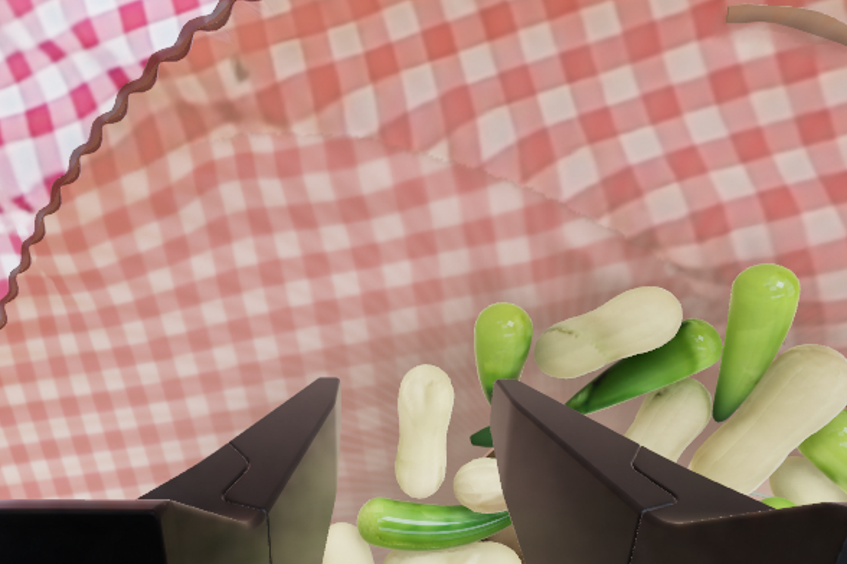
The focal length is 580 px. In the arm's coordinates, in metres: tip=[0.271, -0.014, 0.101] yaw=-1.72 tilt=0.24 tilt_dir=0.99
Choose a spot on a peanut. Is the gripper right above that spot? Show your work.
Peanut: pixel (648, 308)
Where the gripper would land: (442, 333)
Error right in the image ≈ 0.048 m
Error up in the image ≈ 0.014 m
Image right, in the arm's axes = (cos(yaw), sin(yaw)) = (cos(-1.72), sin(-1.72)) = (-0.149, -0.989)
Image up, in the arm's axes = (-sin(yaw), cos(yaw)) = (0.989, -0.149)
Move = error right × image right + error up × image up = 0.048 × (-0.149, -0.989) + 0.014 × (0.989, -0.149) = (0.007, -0.050) m
Target = tip + move = (0.271, -0.014) + (0.007, -0.050) = (0.278, -0.064) m
Length of the move = √(0.007² + (-0.050)²) = 0.050 m
Lined up (within 0.02 m)? 0.050 ≥ 0.02, so no
